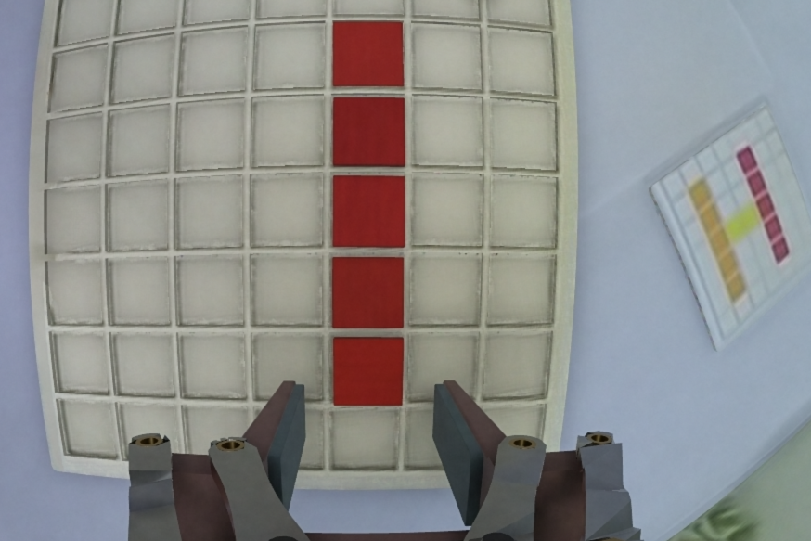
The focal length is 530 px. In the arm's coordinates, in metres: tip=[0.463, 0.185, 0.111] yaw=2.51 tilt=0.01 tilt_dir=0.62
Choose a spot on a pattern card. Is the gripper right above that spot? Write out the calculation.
Pattern card: pixel (762, 213)
Going straight down, the gripper lands at: (368, 392)
Error right in the picture ≈ 0.180 m
Error up in the picture ≈ 0.074 m
Picture right, in the arm's axes = (cos(yaw), sin(yaw)) = (cos(2.51), sin(2.51)) = (-0.807, 0.590)
Picture up, in the arm's axes = (-sin(yaw), cos(yaw)) = (-0.590, -0.807)
Move = error right · picture right + error up · picture up = 0.180 · (-0.807, 0.590) + 0.074 · (-0.590, -0.807) = (-0.189, 0.046) m
Target = tip + move = (0.463, 0.185) + (-0.189, 0.046) = (0.274, 0.231) m
Distance to move = √((-0.189)² + 0.046²) = 0.195 m
Lined up (within 0.02 m)? 0.195 ≥ 0.02, so no
